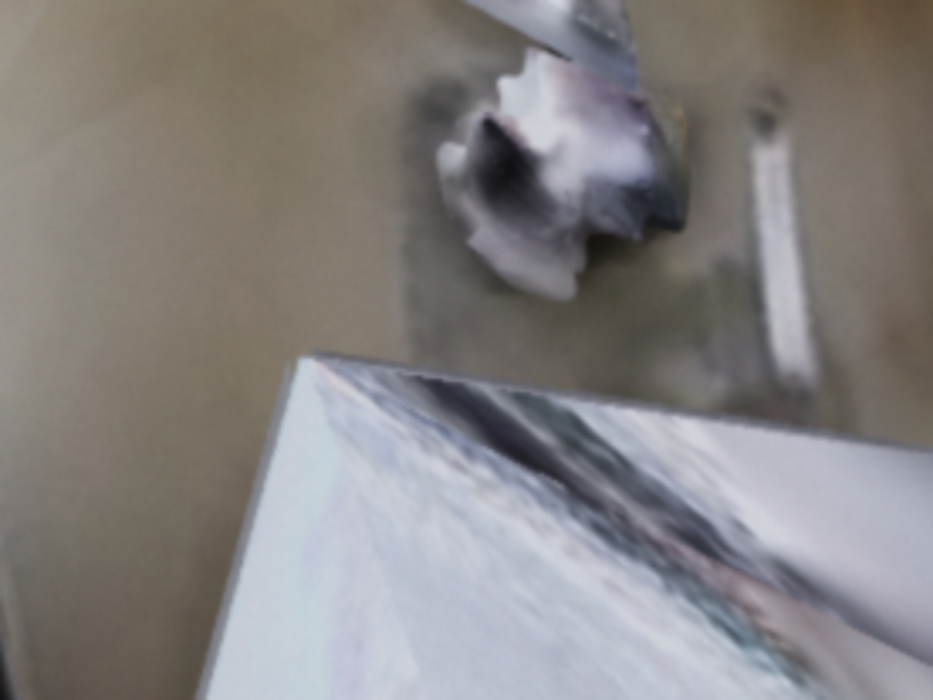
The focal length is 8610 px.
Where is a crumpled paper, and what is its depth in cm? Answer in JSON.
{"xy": [508, 180], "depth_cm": 235.3}
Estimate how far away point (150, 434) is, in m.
2.358
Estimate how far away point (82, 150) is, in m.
2.405
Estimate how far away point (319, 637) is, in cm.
208.9
